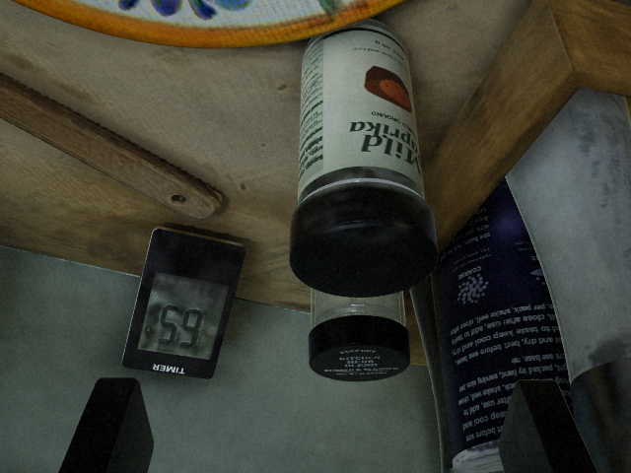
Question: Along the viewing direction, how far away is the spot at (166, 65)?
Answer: 26.3 centimeters

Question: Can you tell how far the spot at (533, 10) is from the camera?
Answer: 23.1 centimeters

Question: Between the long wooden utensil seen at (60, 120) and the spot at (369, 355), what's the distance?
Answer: 18.4 centimeters

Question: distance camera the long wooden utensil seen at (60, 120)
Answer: 27.9 centimeters

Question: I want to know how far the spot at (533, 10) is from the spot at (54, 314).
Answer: 33.5 centimeters

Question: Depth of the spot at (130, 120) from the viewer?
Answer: 29.1 centimeters

